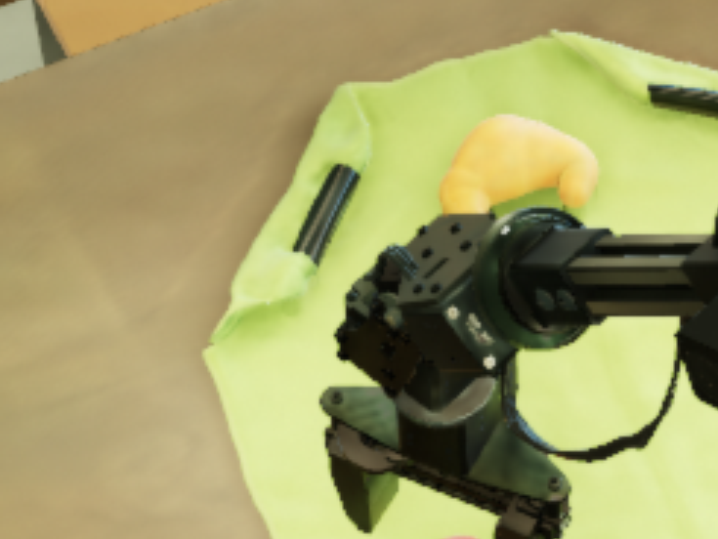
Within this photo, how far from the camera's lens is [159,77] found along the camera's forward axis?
84.43 inches

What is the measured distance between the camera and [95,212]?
2.107 metres

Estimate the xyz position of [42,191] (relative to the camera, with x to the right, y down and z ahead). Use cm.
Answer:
(-12.9, -3.2, 211.4)

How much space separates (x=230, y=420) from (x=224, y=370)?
0.076 ft

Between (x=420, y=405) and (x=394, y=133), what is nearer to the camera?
(x=420, y=405)

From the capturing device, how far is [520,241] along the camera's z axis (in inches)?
68.61

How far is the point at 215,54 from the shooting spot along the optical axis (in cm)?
215.0

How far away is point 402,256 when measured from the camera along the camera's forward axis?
178.5 centimetres

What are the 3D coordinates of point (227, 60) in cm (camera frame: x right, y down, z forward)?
(-5.5, -8.7, 214.8)

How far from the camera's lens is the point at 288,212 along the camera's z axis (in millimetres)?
2087

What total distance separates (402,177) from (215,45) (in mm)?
106

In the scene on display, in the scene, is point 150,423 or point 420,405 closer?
point 420,405

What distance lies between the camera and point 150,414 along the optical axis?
2049 mm

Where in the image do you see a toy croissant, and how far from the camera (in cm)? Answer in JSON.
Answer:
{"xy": [473, 174], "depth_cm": 208.0}

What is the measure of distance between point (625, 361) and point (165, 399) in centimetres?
18.4

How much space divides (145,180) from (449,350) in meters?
0.383

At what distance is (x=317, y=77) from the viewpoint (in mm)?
2140
